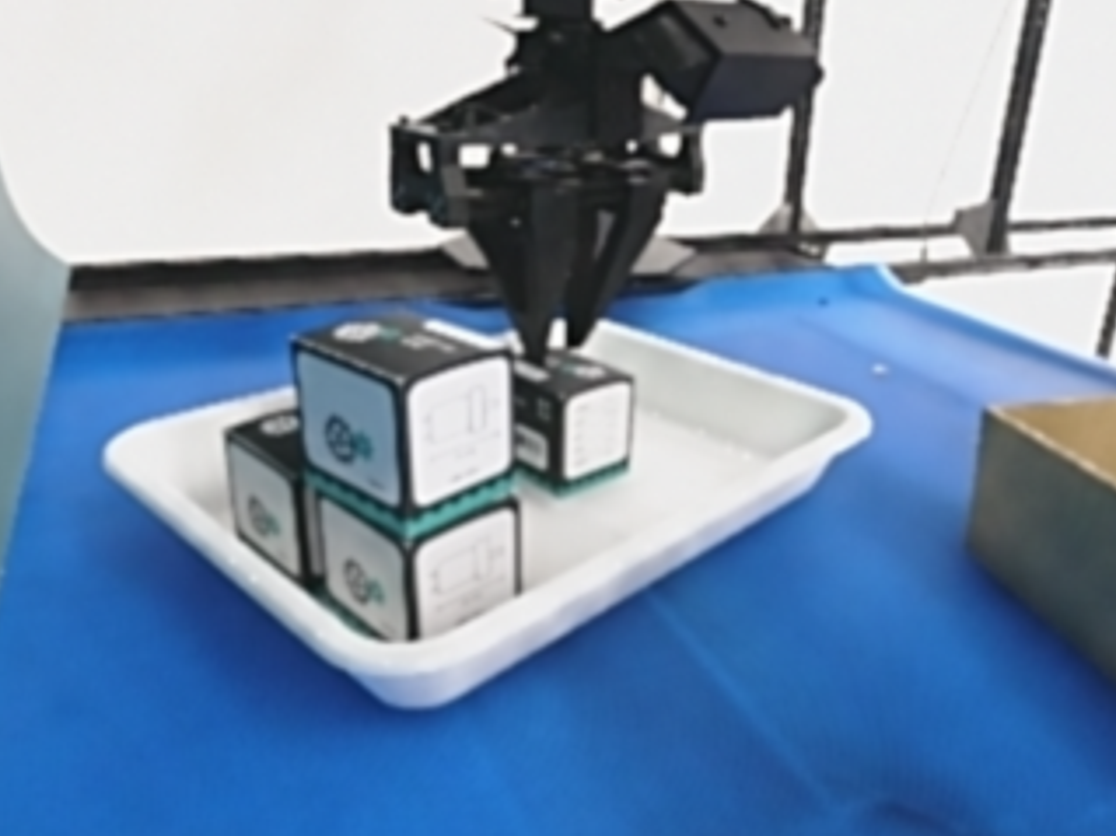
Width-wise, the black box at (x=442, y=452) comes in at 2.8in.
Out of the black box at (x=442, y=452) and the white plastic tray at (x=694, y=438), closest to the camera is the black box.
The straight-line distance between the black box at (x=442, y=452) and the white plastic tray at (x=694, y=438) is 9.3in.
